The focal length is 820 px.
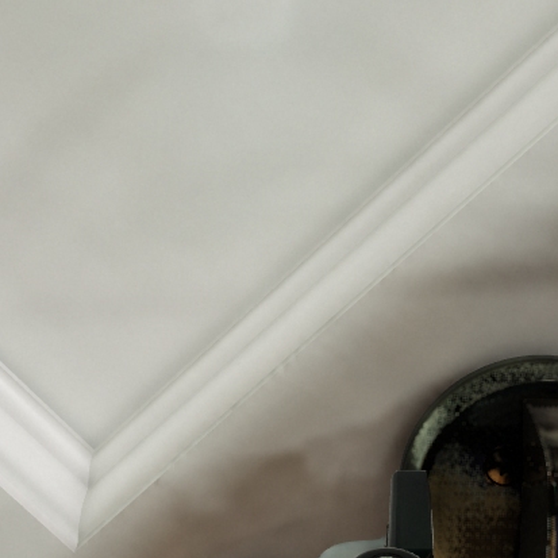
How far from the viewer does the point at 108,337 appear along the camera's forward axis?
0.208 meters

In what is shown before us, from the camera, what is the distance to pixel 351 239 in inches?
7.53

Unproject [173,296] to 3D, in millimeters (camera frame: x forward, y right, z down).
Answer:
(205, -24, 5)

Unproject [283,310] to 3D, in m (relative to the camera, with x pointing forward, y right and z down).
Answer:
(0.195, 0.002, 0.008)

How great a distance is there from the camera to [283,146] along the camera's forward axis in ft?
0.643

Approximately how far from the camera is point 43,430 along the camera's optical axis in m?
0.210

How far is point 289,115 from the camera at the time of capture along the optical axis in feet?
0.639

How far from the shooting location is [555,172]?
171mm

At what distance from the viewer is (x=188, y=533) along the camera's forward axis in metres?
0.195

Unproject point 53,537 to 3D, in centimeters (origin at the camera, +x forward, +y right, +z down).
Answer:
(20.0, -5.4, 6.3)

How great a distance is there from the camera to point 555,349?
0.577ft

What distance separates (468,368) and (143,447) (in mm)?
81

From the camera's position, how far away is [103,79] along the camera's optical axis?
200mm
